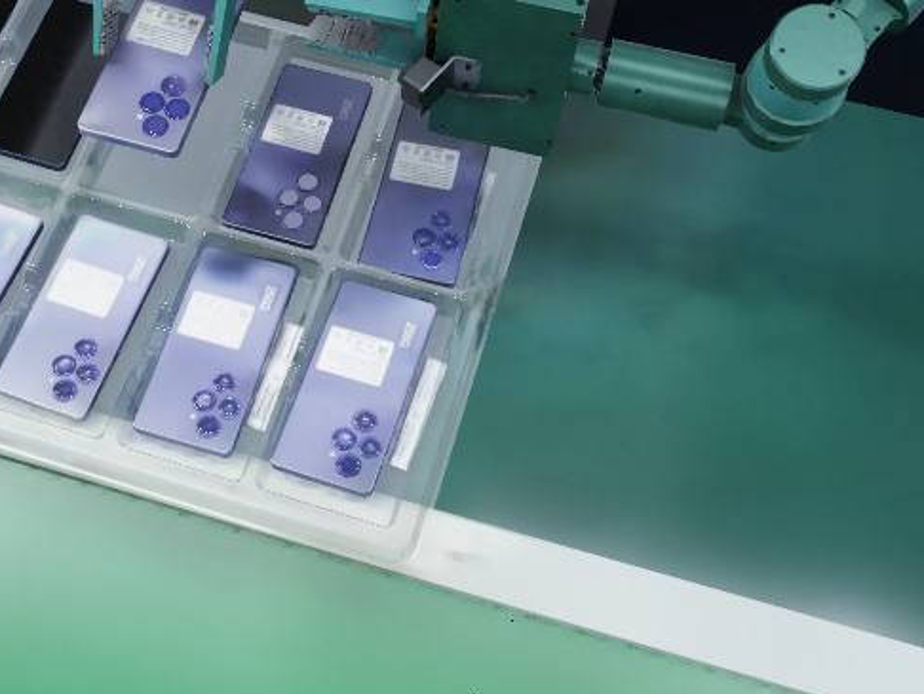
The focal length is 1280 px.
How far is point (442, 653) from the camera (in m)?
0.895
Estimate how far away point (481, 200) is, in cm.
102.8
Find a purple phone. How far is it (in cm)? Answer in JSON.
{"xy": [297, 120], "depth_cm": 105.6}
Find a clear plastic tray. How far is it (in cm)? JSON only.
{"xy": [103, 173], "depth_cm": 105.2}
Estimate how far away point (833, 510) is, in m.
0.919
